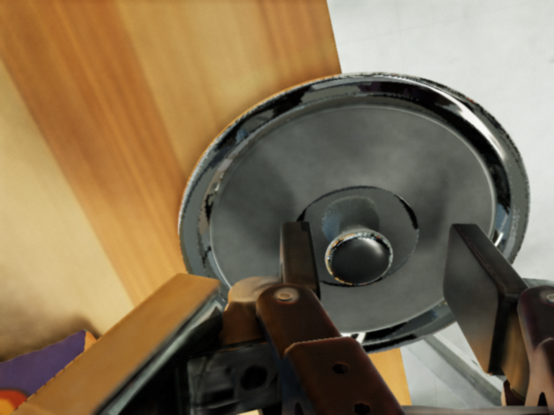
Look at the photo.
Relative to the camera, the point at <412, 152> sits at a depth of 16.5 centimetres.
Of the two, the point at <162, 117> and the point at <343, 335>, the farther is the point at <343, 335>.
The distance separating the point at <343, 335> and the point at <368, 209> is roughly 5.2 centimetres.
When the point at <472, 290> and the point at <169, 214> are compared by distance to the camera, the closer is the point at <472, 290>.
